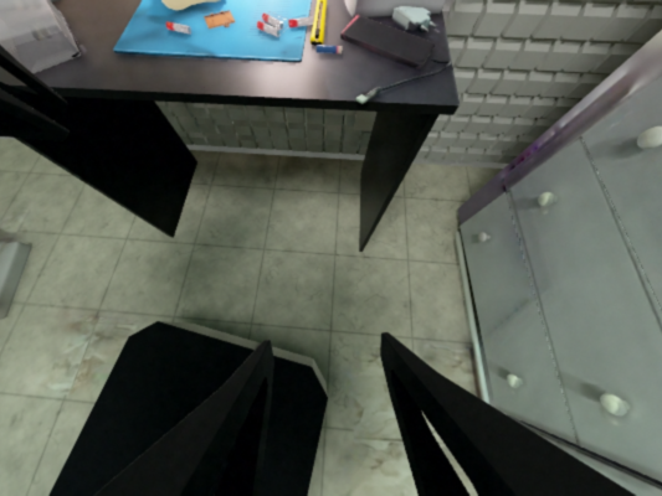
Input: Could you check if the black phone seen at (375, 32) is closer to the camera than 36 inches?
Output: yes
Input: depth of the yellow utility knife seen at (319, 36)
Measure in inches.
Output: 15.2 inches
Input: The white charger plug seen at (421, 22) or point (112, 435): which one is nearer the camera?
Output: the white charger plug seen at (421, 22)
Input: Which is the closer of the two, the blue silicone repair mat seen at (153, 24) or point (149, 349)?
Output: the blue silicone repair mat seen at (153, 24)
Input: How far off is point (606, 207) from whoever took this picture? Measure in inches.
Output: 21.1 inches
Input: At what distance from the camera does point (85, 432) appear? Measure in inches.
Output: 21.7 inches
Input: For this image, determine the depth of point (620, 292). Measure in inches.
Output: 20.1 inches
